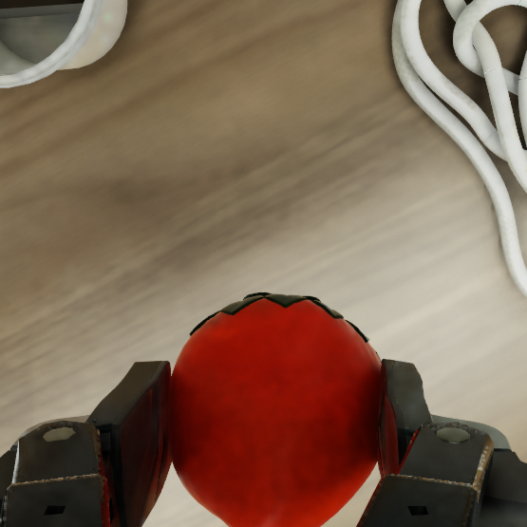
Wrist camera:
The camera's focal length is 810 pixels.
For a student exercise: find the displacement, in the gripper frame, from the fingertips to the white rope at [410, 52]. I need it in cm. right by 3.8, up by 7.5, forward by 12.2
